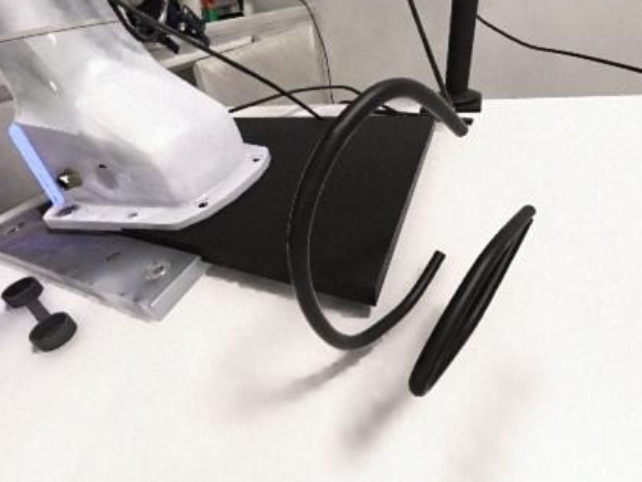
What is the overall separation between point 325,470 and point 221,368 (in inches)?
2.73

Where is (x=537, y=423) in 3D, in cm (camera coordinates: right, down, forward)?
(8.5, 7.0, 13.8)

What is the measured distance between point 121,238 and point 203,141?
10.5cm

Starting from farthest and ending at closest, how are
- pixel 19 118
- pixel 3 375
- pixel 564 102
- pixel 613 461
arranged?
pixel 564 102 → pixel 19 118 → pixel 3 375 → pixel 613 461

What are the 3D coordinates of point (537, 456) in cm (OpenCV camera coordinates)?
(7.9, 7.7, 13.0)

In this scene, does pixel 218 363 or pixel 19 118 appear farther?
pixel 19 118

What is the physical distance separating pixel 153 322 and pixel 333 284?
118mm

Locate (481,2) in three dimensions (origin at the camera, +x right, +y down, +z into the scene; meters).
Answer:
(0.666, -1.019, 1.220)

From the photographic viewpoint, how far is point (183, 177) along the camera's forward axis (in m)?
0.233

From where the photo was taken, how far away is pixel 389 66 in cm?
149.7

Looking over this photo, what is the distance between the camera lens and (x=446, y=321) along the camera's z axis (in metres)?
0.099

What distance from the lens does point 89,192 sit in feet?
0.847

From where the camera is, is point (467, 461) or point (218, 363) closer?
point (467, 461)

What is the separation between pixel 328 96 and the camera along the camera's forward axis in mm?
1710

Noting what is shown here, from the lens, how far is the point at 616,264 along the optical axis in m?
0.189

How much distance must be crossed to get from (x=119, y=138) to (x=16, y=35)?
0.097 metres

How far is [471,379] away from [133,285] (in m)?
0.202

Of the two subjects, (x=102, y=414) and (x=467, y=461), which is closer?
(x=467, y=461)

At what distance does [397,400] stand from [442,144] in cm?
27.2

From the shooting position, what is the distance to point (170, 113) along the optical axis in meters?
0.228

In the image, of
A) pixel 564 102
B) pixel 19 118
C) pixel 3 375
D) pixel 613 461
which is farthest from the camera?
pixel 564 102

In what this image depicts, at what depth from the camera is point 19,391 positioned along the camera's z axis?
173 millimetres

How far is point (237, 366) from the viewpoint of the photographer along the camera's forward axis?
0.169 metres
